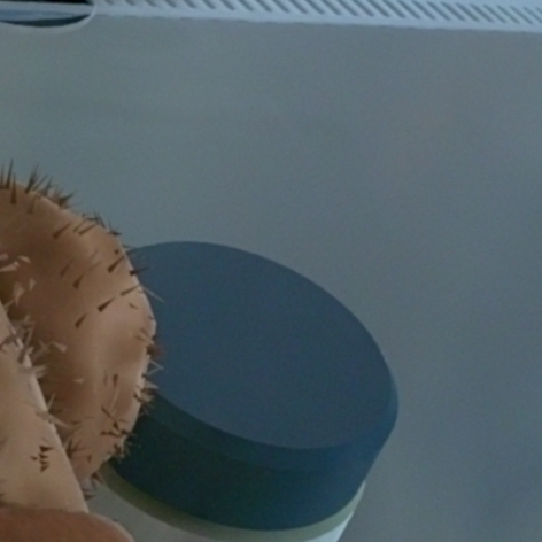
the depth at the spot at 213,326, in inches?
Answer:
12.1 inches.
the depth at the spot at 105,255, in inches?
Answer:
8.7 inches.
the depth at the spot at 130,488, in inches?
Answer:
11.5 inches.
the depth at the spot at 354,402, in inches?
Answer:
12.0 inches.
the depth at the spot at 46,295, in inches?
Answer:
8.2 inches.
the depth at the spot at 140,250, in inches?
Answer:
12.5 inches.
How far apart, point to point, are the spot at 46,295 and the spot at 105,255, in inches?
Answer:
0.6 inches.
